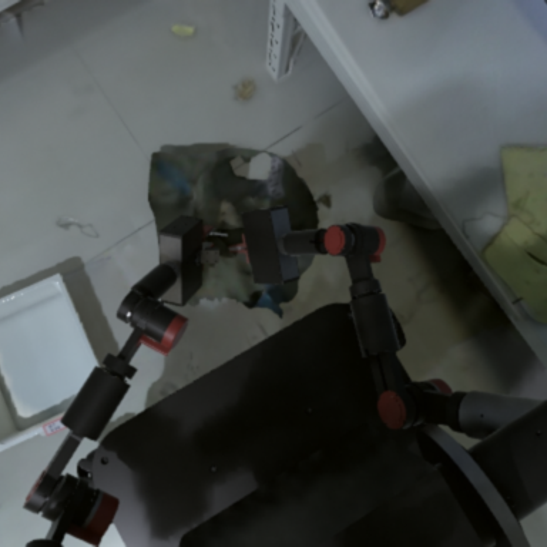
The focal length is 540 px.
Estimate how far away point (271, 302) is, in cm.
114.2
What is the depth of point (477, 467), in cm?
50.6
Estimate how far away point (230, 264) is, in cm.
114.0
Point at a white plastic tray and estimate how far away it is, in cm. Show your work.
Pixel: (32, 363)
Endpoints: (0, 299), (57, 431)
Size in pixels = sqrt((57 - 0)^2 + (431 - 299)^2) = 144 px
Real size: about 30.2 cm
Distance from the camera = focal length * real size / size in pixels = 540 * 30.2 / 144 = 113.2 cm
